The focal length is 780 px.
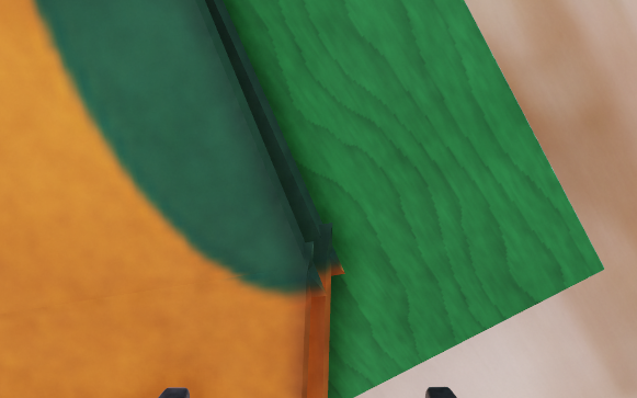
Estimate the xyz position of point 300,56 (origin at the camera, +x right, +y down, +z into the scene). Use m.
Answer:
(-0.003, -0.027, 0.148)

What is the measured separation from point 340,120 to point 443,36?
2.5 centimetres

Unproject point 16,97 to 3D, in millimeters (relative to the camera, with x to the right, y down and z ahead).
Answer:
(-54, -18, 141)

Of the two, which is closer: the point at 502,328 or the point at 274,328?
the point at 274,328

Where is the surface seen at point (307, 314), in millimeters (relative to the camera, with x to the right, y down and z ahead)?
(-2, 23, 158)

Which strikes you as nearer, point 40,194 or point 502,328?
point 40,194

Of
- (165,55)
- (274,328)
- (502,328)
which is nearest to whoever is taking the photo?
(165,55)

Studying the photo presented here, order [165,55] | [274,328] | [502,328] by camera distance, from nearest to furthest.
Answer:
[165,55] → [274,328] → [502,328]

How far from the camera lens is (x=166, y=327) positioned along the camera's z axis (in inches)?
6.20

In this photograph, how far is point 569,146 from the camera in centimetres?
23.9

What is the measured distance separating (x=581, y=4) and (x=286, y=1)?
4.53 inches

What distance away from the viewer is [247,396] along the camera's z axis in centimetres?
16.5

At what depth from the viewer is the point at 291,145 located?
15.4cm

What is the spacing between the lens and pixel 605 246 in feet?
0.83

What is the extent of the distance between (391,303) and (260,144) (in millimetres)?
48

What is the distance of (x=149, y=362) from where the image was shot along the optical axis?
0.527 ft

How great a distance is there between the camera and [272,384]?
0.537 ft

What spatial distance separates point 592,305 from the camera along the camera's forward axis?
26.0cm

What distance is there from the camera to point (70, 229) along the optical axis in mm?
150

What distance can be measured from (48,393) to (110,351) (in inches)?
0.68

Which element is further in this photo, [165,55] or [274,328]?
[274,328]

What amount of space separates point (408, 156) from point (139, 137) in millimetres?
52

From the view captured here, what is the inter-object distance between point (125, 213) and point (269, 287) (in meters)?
0.03
